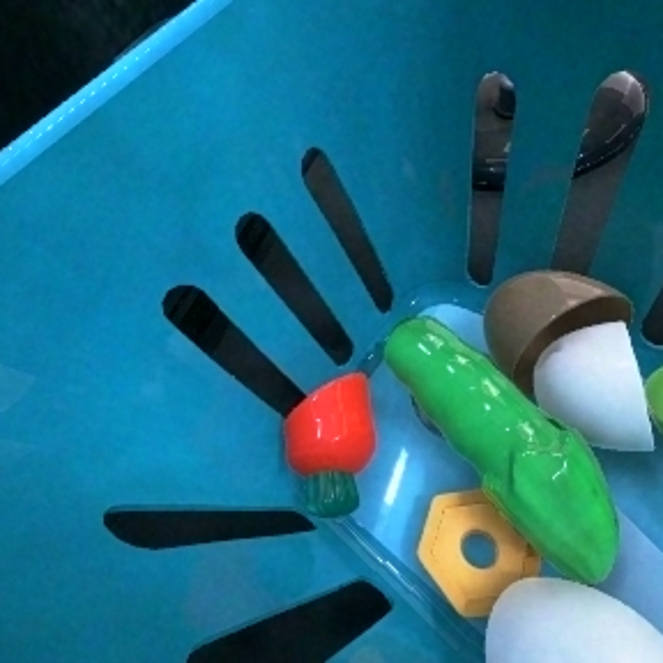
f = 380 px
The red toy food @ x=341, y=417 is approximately 3.2 cm in width.
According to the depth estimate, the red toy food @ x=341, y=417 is 12.5 cm from the camera.
